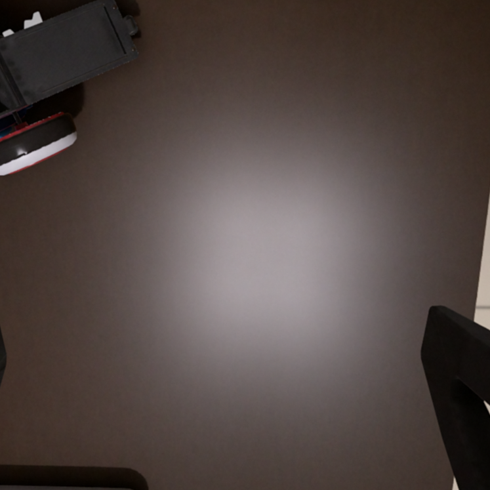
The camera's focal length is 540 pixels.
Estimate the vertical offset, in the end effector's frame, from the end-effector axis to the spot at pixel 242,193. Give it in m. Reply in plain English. The TCP, moving up or down in the gripper's frame to center on the spot at pixel 242,193, needs to go 0.066 m down.
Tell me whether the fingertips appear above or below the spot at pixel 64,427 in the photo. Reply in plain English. In the photo, the fingertips are above the spot at pixel 64,427.
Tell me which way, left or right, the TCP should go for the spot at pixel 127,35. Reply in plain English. The spot at pixel 127,35 is positioned to the gripper's left.
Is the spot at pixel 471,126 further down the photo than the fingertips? No.
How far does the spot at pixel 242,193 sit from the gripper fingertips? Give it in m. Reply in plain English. Right now, the spot at pixel 242,193 is 0.204 m from the gripper tips.
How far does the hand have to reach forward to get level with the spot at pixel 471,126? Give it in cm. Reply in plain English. In the gripper's forward direction, the gap from the tips to the spot at pixel 471,126 measures 19.5 cm.
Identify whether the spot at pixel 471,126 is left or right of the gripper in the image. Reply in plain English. The side of the gripper that the spot at pixel 471,126 is on is the right.
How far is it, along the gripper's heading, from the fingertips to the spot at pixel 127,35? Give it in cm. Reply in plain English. Looking down the gripper's axis, the fingertips are behind the spot at pixel 127,35 by 19.1 cm.
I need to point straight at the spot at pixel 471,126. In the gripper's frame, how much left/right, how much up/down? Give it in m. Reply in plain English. The sideways and vertical offset from the gripper's axis to the spot at pixel 471,126 is 0.142 m right and 0.025 m down.
